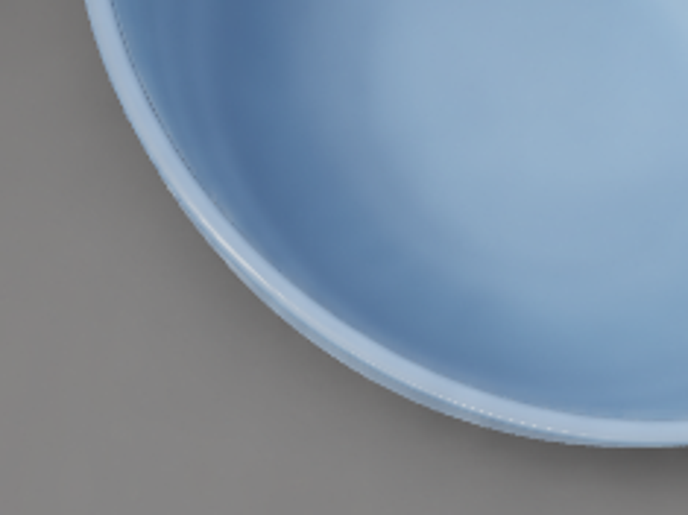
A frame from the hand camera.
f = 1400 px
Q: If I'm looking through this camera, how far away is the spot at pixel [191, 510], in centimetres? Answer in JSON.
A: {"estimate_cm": 20.8}
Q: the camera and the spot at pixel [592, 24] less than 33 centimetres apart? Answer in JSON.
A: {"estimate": true}
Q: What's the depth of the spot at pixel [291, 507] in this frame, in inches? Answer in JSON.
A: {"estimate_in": 8.2}
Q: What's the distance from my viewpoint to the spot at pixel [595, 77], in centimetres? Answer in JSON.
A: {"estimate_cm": 23.1}
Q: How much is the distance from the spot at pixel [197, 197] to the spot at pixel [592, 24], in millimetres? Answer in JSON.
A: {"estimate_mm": 97}
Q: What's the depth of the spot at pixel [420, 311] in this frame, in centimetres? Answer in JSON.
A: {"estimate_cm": 20.7}
